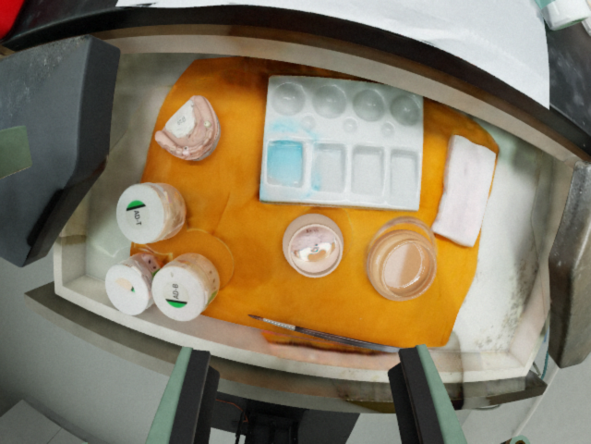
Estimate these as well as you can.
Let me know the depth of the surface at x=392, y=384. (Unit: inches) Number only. 4.0
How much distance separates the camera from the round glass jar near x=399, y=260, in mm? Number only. 285
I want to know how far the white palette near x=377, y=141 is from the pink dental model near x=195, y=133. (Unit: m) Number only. 0.180
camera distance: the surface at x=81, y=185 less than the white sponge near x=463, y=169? yes
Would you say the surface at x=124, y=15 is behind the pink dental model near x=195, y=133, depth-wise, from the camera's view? no
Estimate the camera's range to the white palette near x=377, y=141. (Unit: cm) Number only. 26.1
